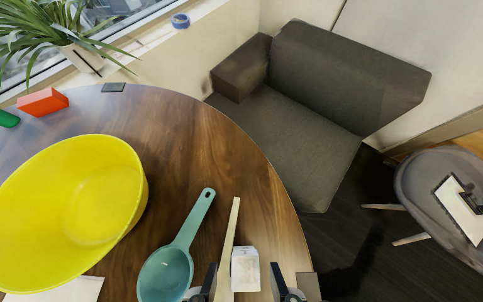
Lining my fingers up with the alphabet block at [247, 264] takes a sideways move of 0.004 m to the right.
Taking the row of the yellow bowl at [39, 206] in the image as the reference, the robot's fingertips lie below it.
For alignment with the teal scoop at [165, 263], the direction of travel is left.
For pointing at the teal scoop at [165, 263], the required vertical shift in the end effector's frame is down.
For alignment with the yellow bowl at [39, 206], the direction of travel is left.
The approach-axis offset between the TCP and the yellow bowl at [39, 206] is 0.050 m.
